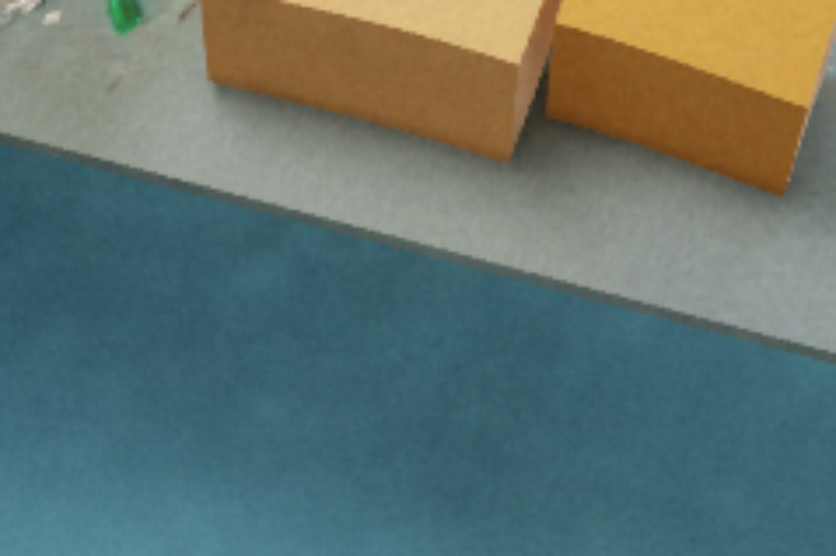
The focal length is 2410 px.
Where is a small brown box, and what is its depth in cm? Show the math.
Location: (701, 5)
Endpoints: (563, 0), (821, 86)
Apparent size = sqrt((821 - 563)^2 + (86 - 0)^2) = 272 px
True size ≈ 29.9 cm
Depth = focal length * true size / apparent size = 2410 * 29.9 / 272 = 264.9 cm
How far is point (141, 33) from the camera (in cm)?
286.6
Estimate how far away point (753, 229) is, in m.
2.733
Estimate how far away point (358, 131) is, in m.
2.794
